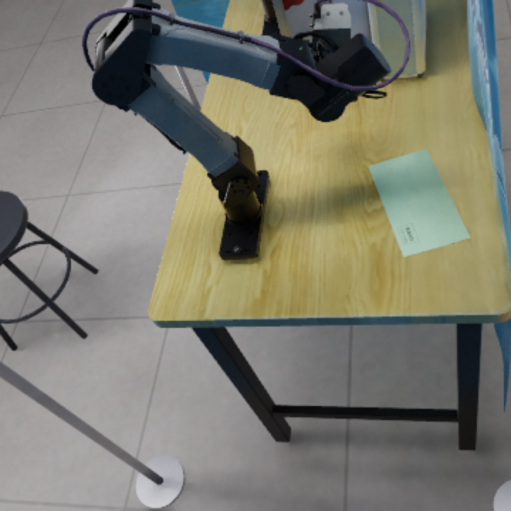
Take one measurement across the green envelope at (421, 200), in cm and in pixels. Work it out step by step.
Actual size ≈ 10.7 cm
Edge pixels: (387, 214), (447, 191)
Apparent size = √((447 − 387)² + (214 − 191)²) = 64 px
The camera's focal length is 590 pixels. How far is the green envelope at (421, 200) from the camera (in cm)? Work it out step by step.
Depth = focal length × actual size / apparent size = 590 × 10.7 / 64 = 98.6 cm
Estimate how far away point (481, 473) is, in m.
1.42
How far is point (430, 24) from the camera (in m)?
1.28
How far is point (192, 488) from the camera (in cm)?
158.1
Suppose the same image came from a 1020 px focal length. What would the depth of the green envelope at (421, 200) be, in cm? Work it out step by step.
Depth = focal length × actual size / apparent size = 1020 × 10.7 / 64 = 170.5 cm
